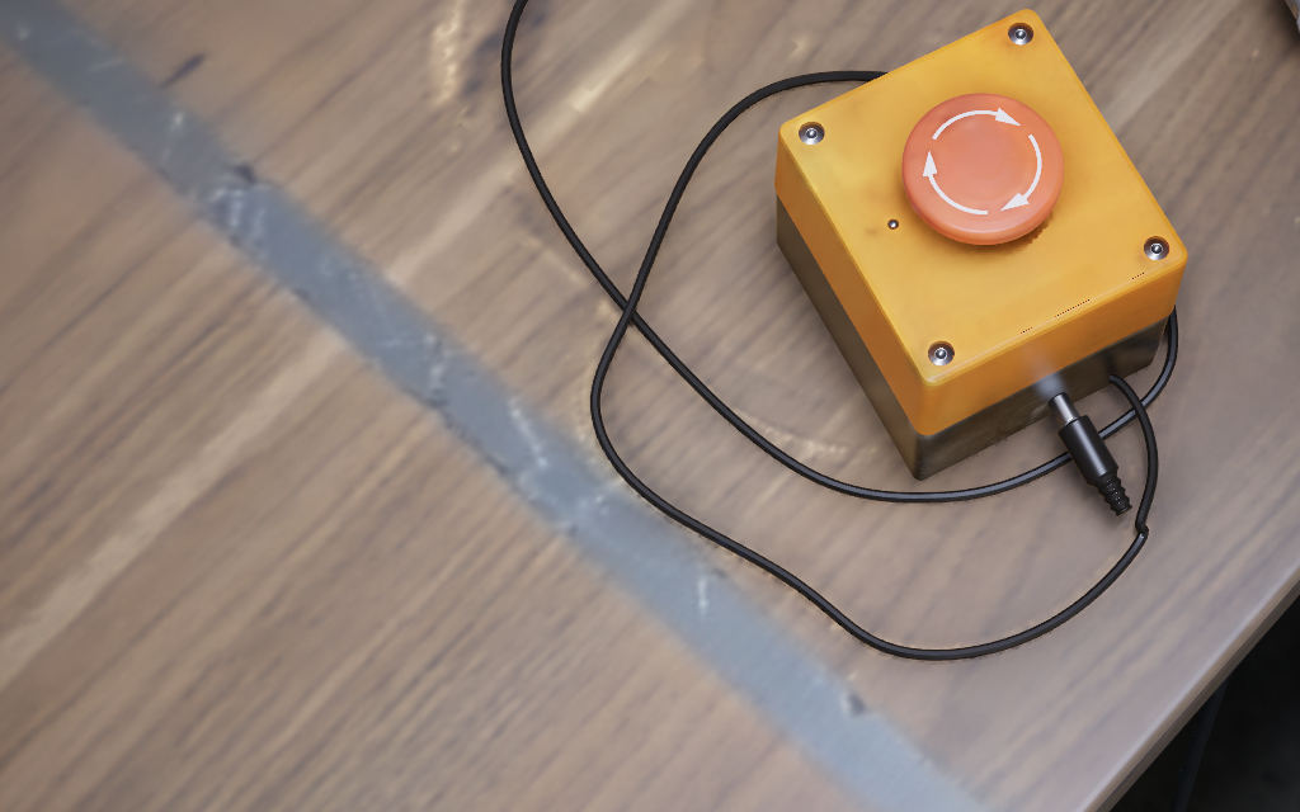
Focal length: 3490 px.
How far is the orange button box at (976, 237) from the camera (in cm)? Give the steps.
True size ≈ 11.9 cm
Edge pixels: (882, 76), (1129, 500)
Size in the image = √((1129 − 882)² + (500 − 76)²) = 491 px
Distance = focal length × true size / size in the image = 3490 × 11.9 / 491 = 84.6 cm
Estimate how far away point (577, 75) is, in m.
0.906
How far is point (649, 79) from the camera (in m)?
0.905
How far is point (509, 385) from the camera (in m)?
0.875
